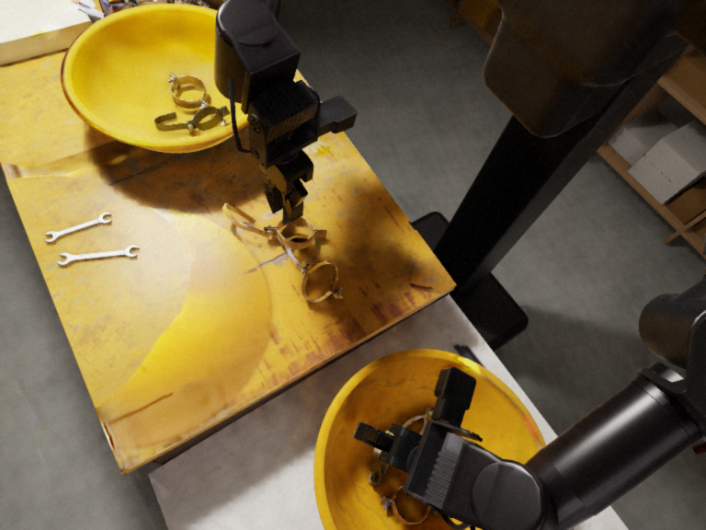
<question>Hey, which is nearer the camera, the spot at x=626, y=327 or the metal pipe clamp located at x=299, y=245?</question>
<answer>the metal pipe clamp located at x=299, y=245</answer>
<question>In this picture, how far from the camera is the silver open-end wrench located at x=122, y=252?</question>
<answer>82.9 centimetres</answer>
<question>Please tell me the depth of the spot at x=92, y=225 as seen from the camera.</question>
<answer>84.7 centimetres</answer>
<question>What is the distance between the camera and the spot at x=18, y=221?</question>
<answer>182.2 centimetres</answer>
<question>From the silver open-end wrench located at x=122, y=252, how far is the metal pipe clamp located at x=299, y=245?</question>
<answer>31.1 centimetres</answer>
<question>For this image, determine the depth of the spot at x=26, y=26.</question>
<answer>98.7 centimetres</answer>
